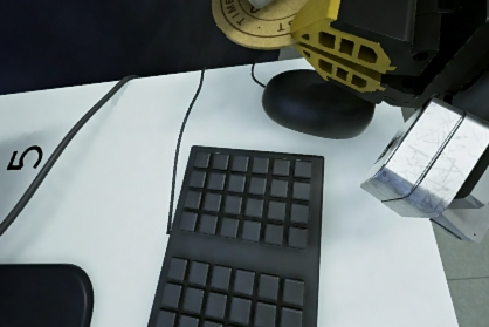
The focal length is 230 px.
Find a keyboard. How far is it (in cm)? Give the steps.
Pixel: (241, 225)
Opposite edges: (155, 291), (317, 298)
Apparent span = sqrt((317 - 155)**2 + (298 - 291)**2) = 162 px
Real span ~ 13.4 cm
Depth = focal length * real span / apparent span = 230 * 13.4 / 162 = 19.0 cm
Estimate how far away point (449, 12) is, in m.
0.101
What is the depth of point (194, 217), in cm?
20.3
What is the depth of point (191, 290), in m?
0.183
